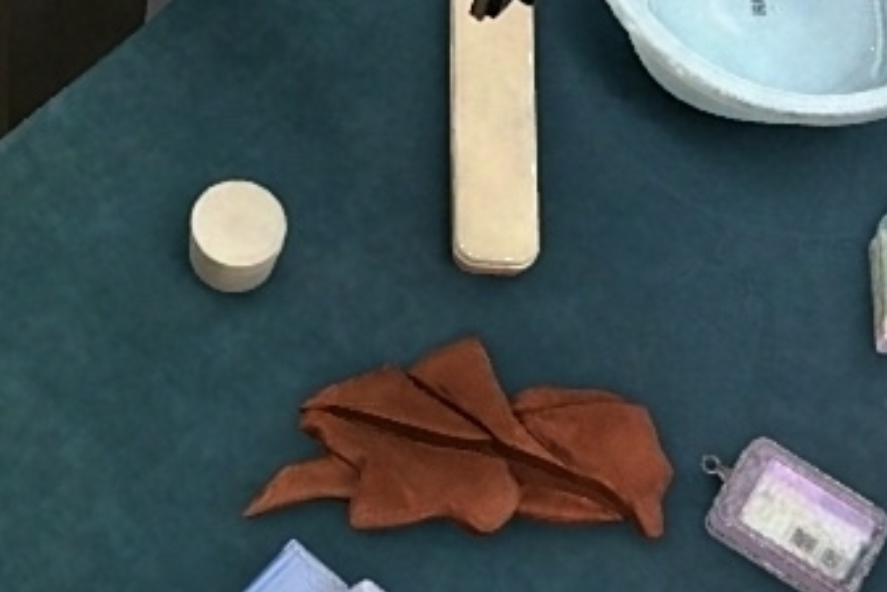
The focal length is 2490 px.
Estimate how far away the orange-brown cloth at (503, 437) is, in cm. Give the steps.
Physical span: about 20.4 cm
Opposite edges: (300, 428), (660, 445)
Span in pixels = sqrt((660 - 300)^2 + (445 - 428)^2) = 360 px
Distance = focal length * physical span / span in pixels = 2490 * 20.4 / 360 = 141.1 cm
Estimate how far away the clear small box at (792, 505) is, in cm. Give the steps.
Physical span: about 6.3 cm
Opposite edges: (757, 562), (816, 468)
Span in pixels = sqrt((816 - 757)^2 + (562 - 468)^2) = 111 px
Distance = focal length * physical span / span in pixels = 2490 * 6.3 / 111 = 141.3 cm
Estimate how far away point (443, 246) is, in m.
1.474
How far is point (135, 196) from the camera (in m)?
1.464
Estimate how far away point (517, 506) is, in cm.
138.5
